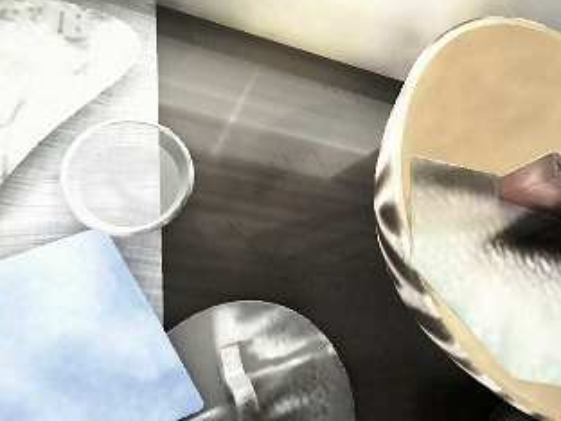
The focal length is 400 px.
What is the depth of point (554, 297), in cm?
25.9
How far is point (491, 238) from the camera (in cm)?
25.4
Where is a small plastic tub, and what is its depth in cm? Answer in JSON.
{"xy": [153, 164], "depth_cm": 34.7}
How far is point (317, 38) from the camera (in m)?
0.440
